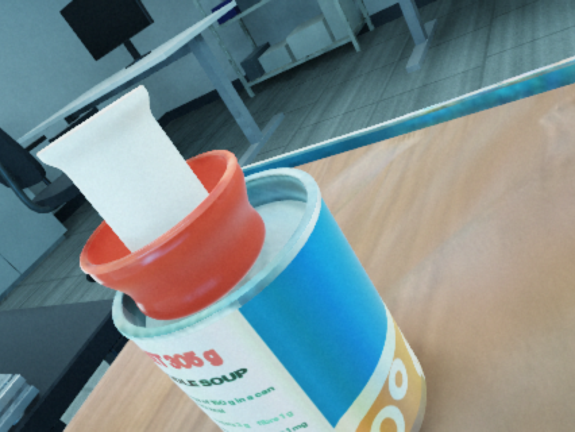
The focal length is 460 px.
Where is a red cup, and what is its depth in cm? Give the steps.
Position in the image: (178, 257)
Opposite edges: (119, 291), (247, 197)
Size in the image = sqrt((247 - 119)^2 + (291 - 197)^2) = 159 px
Physical size: about 3.7 cm
Depth = focal length * physical size / size in the image = 460 * 3.7 / 159 = 10.7 cm
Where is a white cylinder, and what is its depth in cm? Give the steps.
Position in the image: (154, 177)
Opposite edges: (89, 200), (173, 144)
Size in the image = sqrt((173 - 89)^2 + (200 - 144)^2) = 101 px
Physical size: about 2.4 cm
Depth = focal length * physical size / size in the image = 460 * 2.4 / 101 = 10.9 cm
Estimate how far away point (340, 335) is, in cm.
11.4
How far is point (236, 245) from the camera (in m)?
0.11
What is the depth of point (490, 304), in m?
0.16
